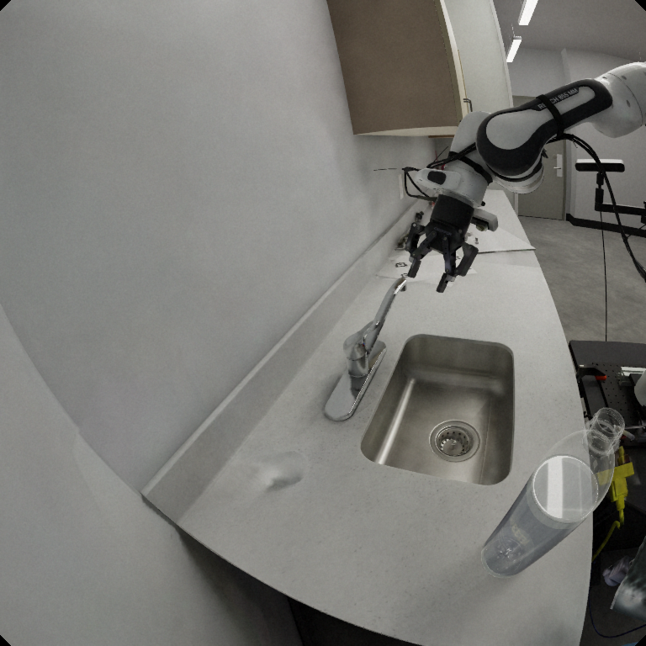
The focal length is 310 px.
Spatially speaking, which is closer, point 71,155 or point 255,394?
point 71,155

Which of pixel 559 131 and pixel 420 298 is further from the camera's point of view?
pixel 420 298

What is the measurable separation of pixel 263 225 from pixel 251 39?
40.0 centimetres

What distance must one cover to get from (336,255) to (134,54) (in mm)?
680

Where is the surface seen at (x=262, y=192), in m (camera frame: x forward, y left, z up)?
(0.539, 0.113, 0.246)

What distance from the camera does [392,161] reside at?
124.3 cm

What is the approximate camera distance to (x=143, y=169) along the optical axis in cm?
32.1

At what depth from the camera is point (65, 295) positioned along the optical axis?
10.18 inches

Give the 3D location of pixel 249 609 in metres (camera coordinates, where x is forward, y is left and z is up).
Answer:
(0.472, 0.166, -0.647)

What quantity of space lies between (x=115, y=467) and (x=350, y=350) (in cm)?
44.7

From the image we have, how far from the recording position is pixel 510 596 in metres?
0.226

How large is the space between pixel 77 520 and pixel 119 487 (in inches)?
4.26

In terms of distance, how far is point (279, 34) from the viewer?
47.9 centimetres

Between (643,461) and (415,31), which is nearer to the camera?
(643,461)

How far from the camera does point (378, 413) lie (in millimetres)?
636

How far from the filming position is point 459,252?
1.161 metres

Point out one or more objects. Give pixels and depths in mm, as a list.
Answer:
- metal sink strainer (455, 432): 664 mm
- clear water bottle (529, 519): 183 mm
- faucet base plate (352, 392): 594 mm
- tap lever (354, 345): 566 mm
- chrome faucet (401, 284): 678 mm

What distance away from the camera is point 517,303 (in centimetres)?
77.8
